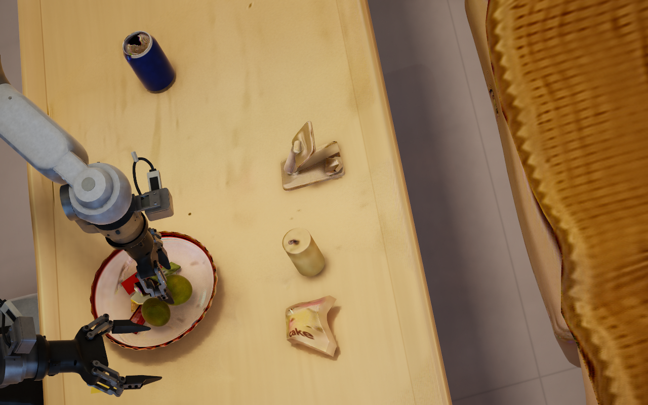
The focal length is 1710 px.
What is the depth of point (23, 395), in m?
3.04
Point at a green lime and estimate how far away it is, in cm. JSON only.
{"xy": [155, 311], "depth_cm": 287.3}
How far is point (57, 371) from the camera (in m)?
2.56
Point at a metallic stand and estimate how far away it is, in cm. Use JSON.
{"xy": [315, 162], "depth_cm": 300.7}
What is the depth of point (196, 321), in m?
2.88
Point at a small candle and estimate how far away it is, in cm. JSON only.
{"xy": [301, 241], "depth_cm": 284.1}
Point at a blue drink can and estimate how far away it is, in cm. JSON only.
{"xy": [149, 66], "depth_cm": 314.0}
